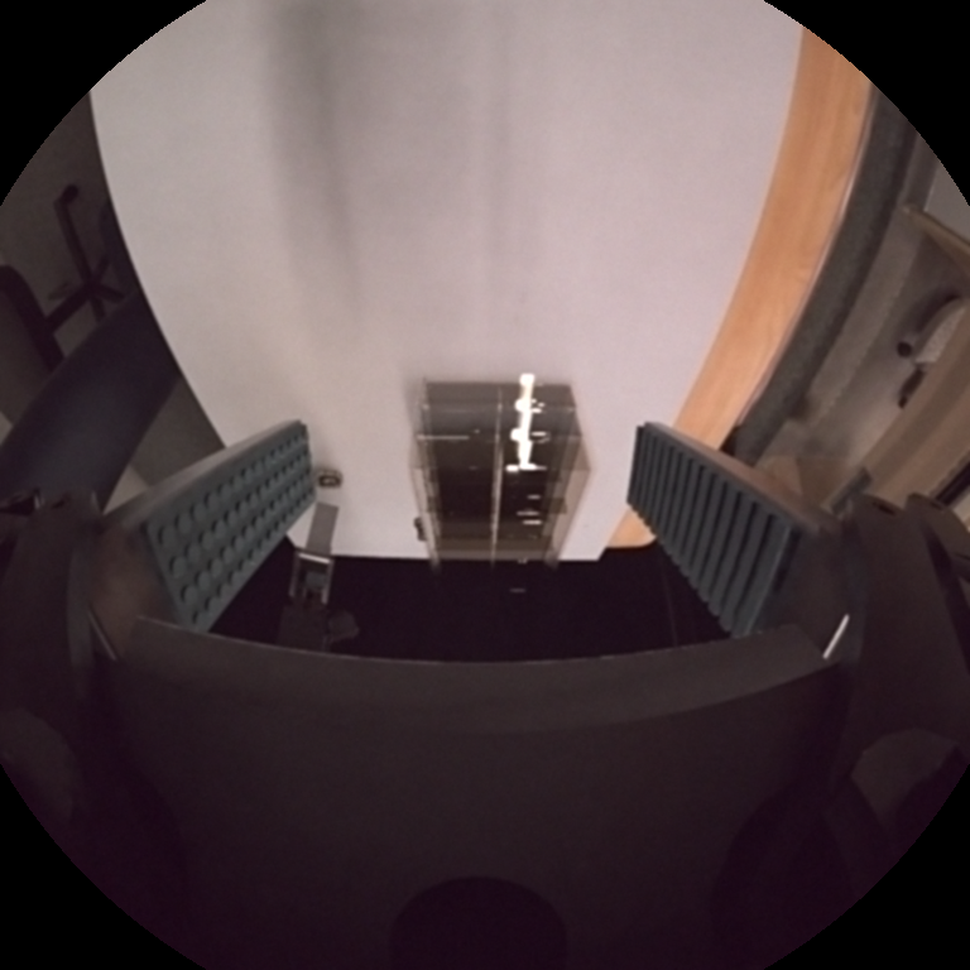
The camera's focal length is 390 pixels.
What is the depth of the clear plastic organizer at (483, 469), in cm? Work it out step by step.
Actual size ≈ 13.1 cm
Edges: (409, 481), (592, 481)
Size in the image = 592 − 409 = 183 px
Distance from the camera = focal length × actual size ÷ size in the image = 390 × 13.1 ÷ 183 = 27.9 cm
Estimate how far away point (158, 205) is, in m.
0.159
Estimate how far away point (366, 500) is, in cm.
46.9
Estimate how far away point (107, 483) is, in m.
0.270
